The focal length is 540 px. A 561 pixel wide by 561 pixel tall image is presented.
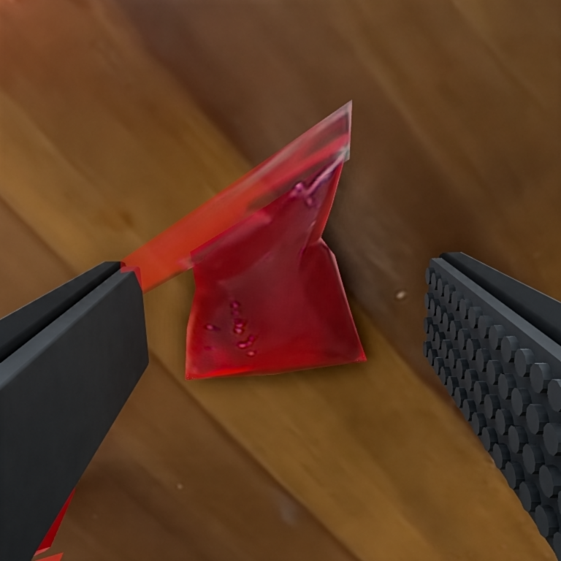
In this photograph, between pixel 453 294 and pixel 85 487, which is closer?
pixel 453 294

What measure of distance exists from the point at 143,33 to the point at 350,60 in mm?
46

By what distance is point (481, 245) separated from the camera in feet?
0.43

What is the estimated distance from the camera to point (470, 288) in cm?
8.1

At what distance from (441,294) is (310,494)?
83 mm

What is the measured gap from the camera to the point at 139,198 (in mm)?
128

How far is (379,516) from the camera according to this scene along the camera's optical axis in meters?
0.15

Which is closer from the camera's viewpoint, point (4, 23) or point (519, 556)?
point (4, 23)

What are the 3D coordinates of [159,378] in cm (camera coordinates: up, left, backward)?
(-2.5, 3.1, -14.0)

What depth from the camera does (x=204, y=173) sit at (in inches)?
4.99

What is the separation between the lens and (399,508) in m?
0.15

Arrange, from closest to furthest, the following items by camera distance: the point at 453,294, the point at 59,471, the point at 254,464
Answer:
1. the point at 59,471
2. the point at 453,294
3. the point at 254,464

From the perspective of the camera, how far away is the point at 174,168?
0.13 m

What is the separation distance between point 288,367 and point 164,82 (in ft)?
0.24

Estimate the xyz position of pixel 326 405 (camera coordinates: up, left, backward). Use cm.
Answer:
(-3.3, -1.2, -14.2)

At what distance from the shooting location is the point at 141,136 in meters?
0.12

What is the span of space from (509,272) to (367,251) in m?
0.04

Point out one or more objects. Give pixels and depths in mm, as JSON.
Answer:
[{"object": "red sachet", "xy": [261, 257], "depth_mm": 113}]
